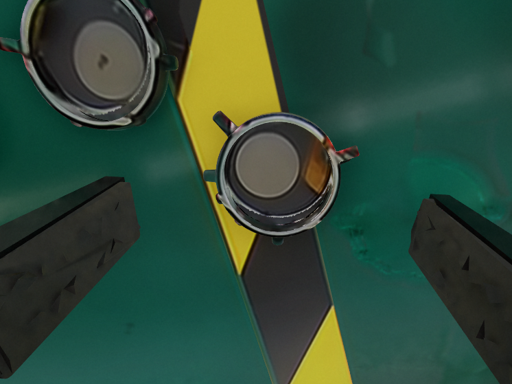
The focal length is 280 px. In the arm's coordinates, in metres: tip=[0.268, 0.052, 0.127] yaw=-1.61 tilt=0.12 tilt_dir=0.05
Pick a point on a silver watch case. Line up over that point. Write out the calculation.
Silver watch case: pixel (261, 193)
Going straight down, the gripper lands at: (279, 179)
Error right in the picture ≈ -0.008 m
Error up in the picture ≈ -0.006 m
Picture right, in the arm's axes = (cos(yaw), sin(yaw)) = (cos(-1.61), sin(-1.61)) = (-0.039, -0.999)
Picture up, in the arm's axes = (-sin(yaw), cos(yaw)) = (0.999, -0.039)
Move = error right × picture right + error up × picture up = -0.008 × (-0.039, -0.999) + (-0.006) × (0.999, -0.039) = (-0.006, 0.008) m
New position = tip + move = (0.268, 0.052) + (-0.006, 0.008) = (0.262, 0.060) m
Length of the move = √((-0.006)² + 0.008²) = 0.010 m
Lined up to begin with (within 0.02 m)? 0.010 < 0.02, so yes
